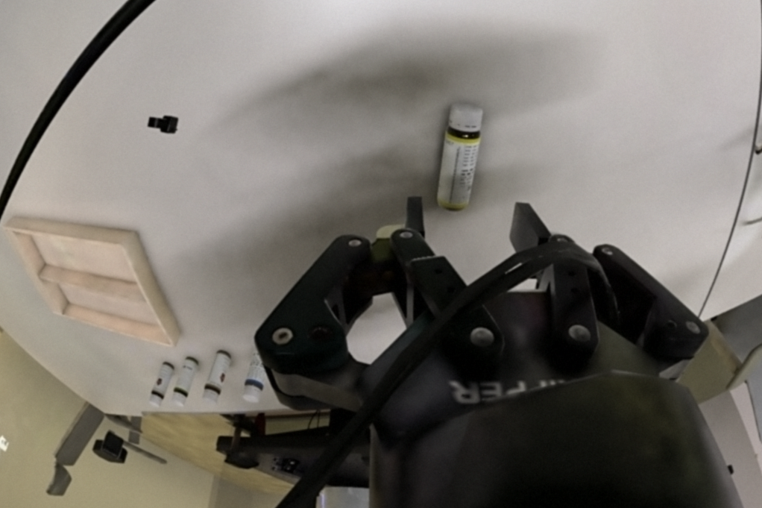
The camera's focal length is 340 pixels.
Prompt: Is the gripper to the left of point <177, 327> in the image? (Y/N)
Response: N

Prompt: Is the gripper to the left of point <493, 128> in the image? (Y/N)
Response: Y

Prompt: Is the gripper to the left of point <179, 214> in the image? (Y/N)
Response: N

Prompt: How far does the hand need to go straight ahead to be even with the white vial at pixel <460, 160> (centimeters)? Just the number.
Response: 7.0

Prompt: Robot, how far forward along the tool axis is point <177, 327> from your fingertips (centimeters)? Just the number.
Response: 11.7

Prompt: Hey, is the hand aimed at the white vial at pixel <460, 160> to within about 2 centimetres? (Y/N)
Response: Y

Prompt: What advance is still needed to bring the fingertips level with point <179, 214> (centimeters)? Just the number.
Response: 9.8

